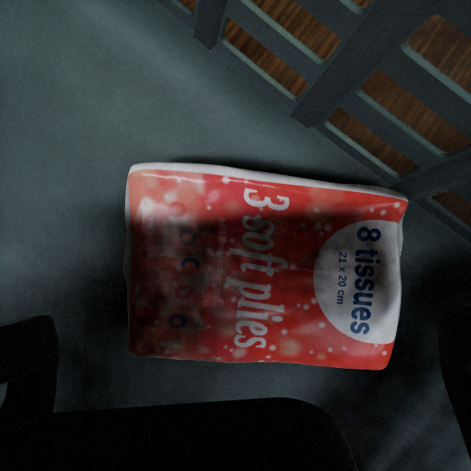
(1) Gripper pointing at the tissue packet with under 3 cm of offset from its axis?
Solution: Yes
(2) From the hand camera, give pixel [266, 221]'s vertical offset from the gripper centerline. No need to be exact.
Solution: 2 cm up
(3) Tell me if the tool tip is pointed at pixel [354, 383] with no more than 2.2 cm of miss.
Solution: No
(4) Need the left-right offset of pixel [334, 157] wrt the fingertips. No need to be exact.
Solution: 3 cm right
(5) To aim at pixel [334, 157], must I shift up or down in what my camera sees?
Solution: Up
